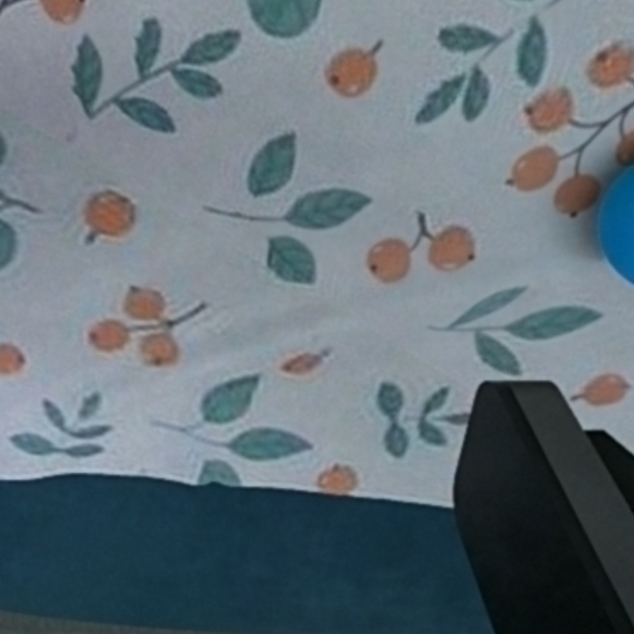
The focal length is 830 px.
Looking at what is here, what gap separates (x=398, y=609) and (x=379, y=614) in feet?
0.045

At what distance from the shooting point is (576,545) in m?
0.075

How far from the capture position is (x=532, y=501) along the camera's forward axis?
3.28 inches

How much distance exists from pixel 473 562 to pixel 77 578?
0.502m

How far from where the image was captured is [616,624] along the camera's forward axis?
0.069 meters

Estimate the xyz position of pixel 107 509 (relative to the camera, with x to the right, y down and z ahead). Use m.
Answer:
(-0.132, 0.121, 0.509)

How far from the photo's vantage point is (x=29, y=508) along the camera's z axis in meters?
0.501

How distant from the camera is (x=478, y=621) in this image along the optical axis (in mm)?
608

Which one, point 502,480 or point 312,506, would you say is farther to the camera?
point 312,506

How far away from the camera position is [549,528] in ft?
0.262

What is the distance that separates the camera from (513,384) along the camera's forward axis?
93 millimetres

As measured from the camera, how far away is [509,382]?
0.093 meters

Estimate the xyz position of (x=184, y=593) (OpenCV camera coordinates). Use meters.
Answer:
(-0.092, 0.188, 0.564)

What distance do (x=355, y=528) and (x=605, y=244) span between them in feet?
0.806

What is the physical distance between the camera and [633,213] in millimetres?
372

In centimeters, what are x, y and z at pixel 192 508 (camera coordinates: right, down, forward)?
(-7.9, 11.9, 51.5)

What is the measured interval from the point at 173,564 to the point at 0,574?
0.117 m

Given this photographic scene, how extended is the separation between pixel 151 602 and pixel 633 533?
539 millimetres
